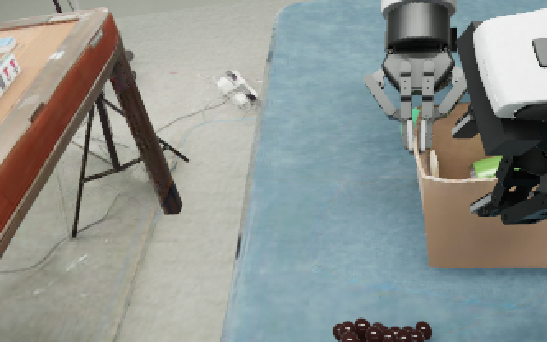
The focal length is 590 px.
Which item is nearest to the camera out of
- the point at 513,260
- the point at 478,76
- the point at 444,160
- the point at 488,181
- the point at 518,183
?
the point at 478,76

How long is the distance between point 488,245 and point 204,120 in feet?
6.032

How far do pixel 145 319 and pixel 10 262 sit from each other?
60.4 centimetres

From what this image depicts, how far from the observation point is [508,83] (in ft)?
1.207

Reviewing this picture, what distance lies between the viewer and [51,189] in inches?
89.30

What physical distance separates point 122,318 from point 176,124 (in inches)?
37.46

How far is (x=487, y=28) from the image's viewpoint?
0.384m

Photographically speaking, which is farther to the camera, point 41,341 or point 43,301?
point 43,301

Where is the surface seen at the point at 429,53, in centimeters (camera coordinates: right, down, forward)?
(18.5, -14.0, 71.1)

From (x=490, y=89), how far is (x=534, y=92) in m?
0.025

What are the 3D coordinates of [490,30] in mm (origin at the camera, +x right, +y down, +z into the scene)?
(138, -90, 382)

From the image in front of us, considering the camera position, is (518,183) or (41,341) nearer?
(518,183)

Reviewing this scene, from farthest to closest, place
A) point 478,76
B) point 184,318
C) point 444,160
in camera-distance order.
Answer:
point 184,318, point 444,160, point 478,76

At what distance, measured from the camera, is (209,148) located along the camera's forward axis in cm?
229.4

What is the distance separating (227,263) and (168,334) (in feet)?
0.917

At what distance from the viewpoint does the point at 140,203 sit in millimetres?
2120

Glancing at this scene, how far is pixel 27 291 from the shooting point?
1887 millimetres

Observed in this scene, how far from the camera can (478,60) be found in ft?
1.273

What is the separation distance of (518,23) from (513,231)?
0.363 m

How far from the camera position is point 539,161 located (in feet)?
1.487

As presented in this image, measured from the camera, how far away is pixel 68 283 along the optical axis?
6.182 feet

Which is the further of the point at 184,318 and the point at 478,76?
the point at 184,318

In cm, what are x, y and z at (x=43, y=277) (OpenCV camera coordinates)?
(-75.1, 34.5, 192.4)
